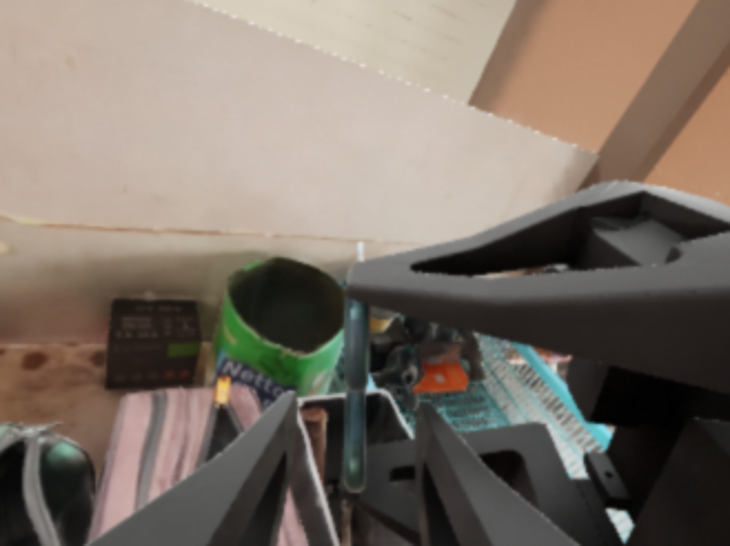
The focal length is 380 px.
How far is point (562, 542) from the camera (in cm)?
5.3
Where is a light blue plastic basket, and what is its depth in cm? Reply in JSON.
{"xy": [484, 396], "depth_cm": 64.0}
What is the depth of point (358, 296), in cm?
8.6
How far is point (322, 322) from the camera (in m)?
0.526
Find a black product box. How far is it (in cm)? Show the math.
Pixel: (160, 329)
Edge pixels: (152, 385), (155, 299)
Size in pixels = sqrt((155 - 152)^2 + (385 - 299)^2) = 86 px
Real size ≈ 10.1 cm
Depth = focal length * real size / size in pixels = 380 * 10.1 / 86 = 44.6 cm
